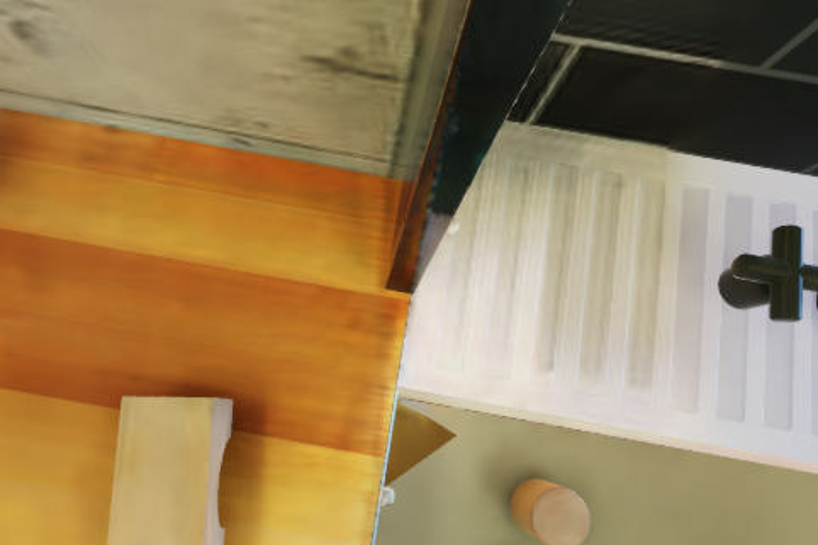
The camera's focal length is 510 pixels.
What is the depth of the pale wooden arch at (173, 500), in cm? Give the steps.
Real size ≈ 3.1 cm
Endpoints: (112, 496), (217, 503)
Size in the image = √((217 - 112)² + (503 - 496)²) = 105 px
Distance = focal length · real size / size in the image = 510 · 3.1 / 105 = 15.1 cm
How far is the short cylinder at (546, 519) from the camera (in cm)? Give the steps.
Real size ≈ 2.7 cm
Endpoints: (537, 539), (563, 487)
Size in the image = √((563 - 537)² + (539 - 487)²) = 58 px
Distance = focal length · real size / size in the image = 510 · 2.7 / 58 = 23.7 cm
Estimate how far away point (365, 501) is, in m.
0.19
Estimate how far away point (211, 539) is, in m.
0.16
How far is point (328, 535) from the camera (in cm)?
18.4
